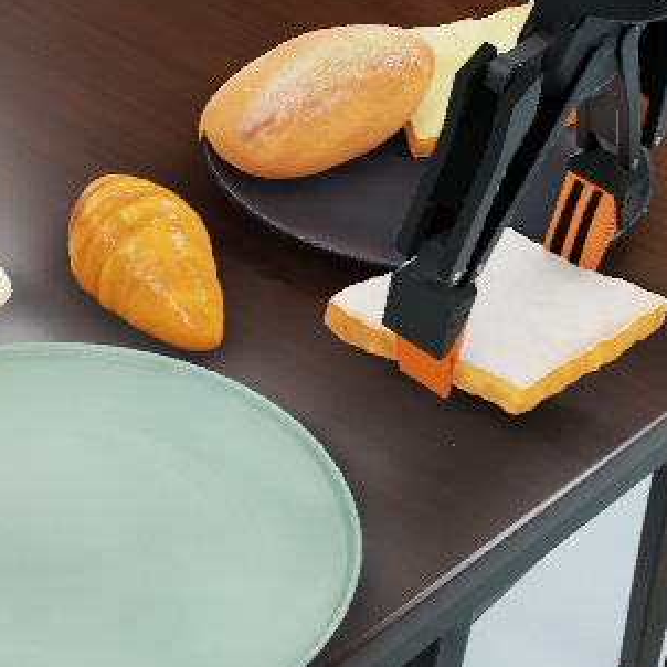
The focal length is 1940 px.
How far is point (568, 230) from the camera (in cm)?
93.6
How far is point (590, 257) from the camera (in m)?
0.934
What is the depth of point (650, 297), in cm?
92.4
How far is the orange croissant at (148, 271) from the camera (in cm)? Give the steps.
True size ≈ 6.9 cm
Endpoints: (119, 316), (191, 207)
Size in pixels = sqrt((191 - 119)^2 + (316 - 207)^2) = 131 px
Depth = focal length * true size / size in pixels = 1940 * 6.9 / 131 = 102.2 cm
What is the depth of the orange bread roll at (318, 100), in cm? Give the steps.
True size ≈ 13.9 cm
Endpoints: (216, 152), (430, 45)
Size in pixels = sqrt((430 - 216)^2 + (152 - 45)^2) = 239 px
Depth = focal length * true size / size in pixels = 1940 * 13.9 / 239 = 112.8 cm
